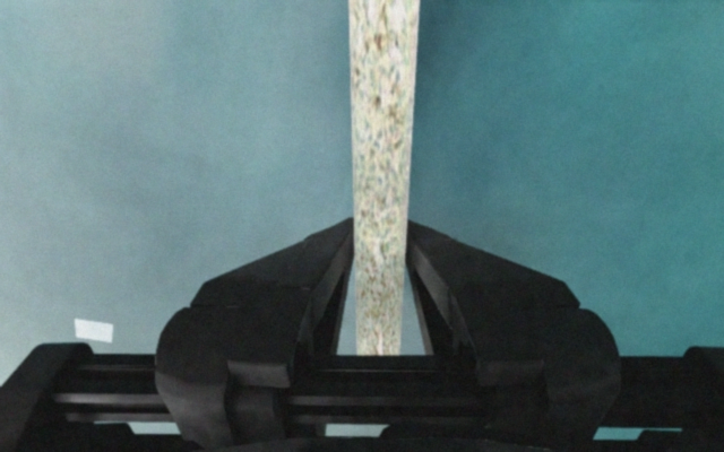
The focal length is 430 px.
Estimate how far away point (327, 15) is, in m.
0.16
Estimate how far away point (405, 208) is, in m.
0.12
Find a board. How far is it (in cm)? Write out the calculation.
Location: (379, 96)
Edge pixels: (352, 177), (409, 177)
Size in the image = 409 - 352 = 57 px
Actual size: about 1.5 cm
Distance = focal length * actual size / size in the image = 430 * 1.5 / 57 = 11.3 cm
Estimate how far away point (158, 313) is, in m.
0.26
